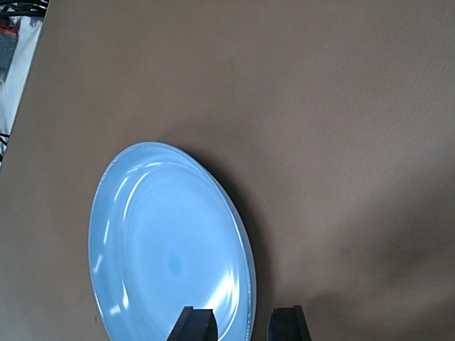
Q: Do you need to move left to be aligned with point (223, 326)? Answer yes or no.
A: Yes.
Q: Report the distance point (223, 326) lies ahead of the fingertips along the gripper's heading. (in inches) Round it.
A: ~3 in.
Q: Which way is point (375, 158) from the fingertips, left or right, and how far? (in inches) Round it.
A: 3 in to the right.
